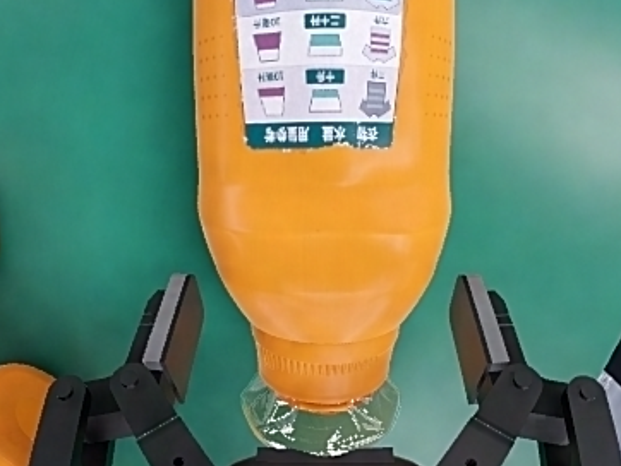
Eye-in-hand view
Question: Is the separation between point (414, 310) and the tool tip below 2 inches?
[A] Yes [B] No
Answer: B

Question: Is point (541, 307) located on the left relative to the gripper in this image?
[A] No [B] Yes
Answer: A

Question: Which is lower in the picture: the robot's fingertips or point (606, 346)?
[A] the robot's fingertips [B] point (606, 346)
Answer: B

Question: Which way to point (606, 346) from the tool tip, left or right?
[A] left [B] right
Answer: B

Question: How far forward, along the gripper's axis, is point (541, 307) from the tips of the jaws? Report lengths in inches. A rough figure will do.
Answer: 1 inch

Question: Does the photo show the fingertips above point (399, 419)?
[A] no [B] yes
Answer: B

